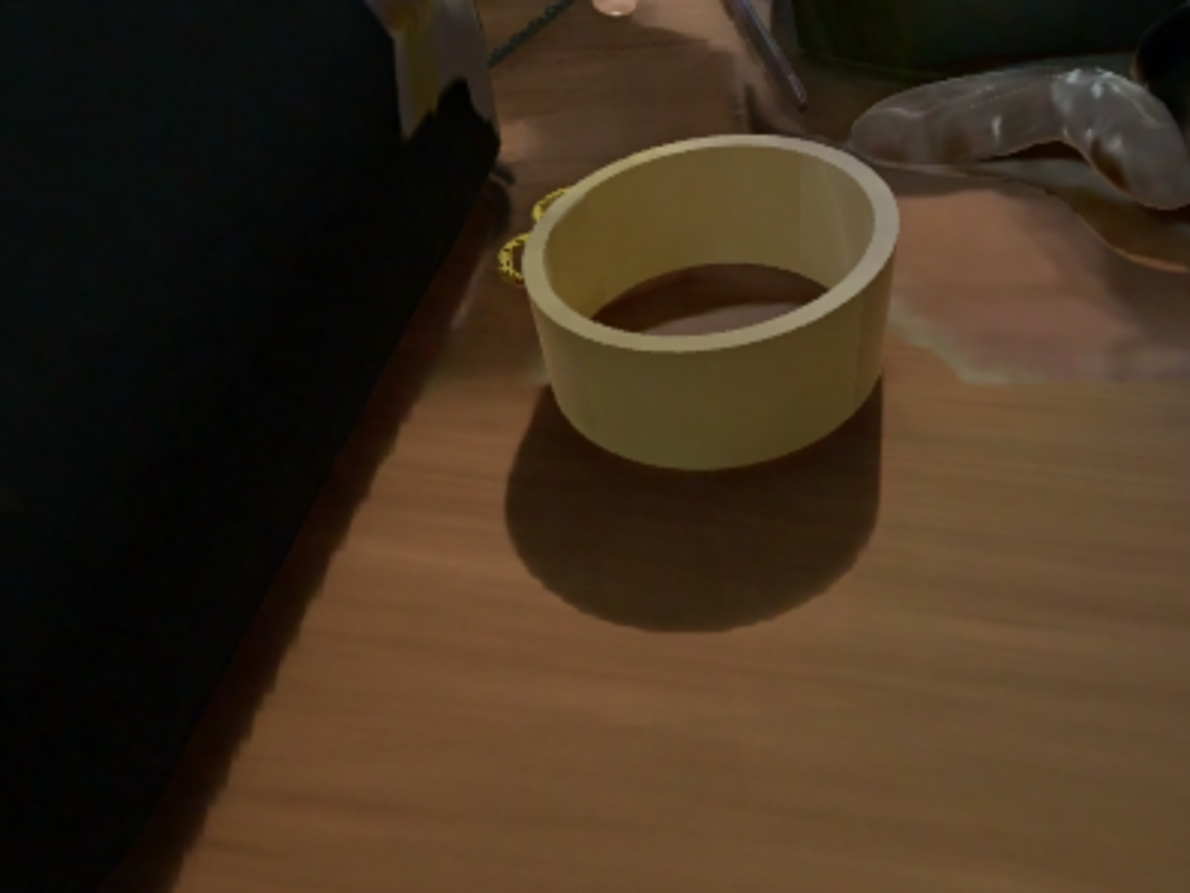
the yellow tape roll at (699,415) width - 8.1 cm
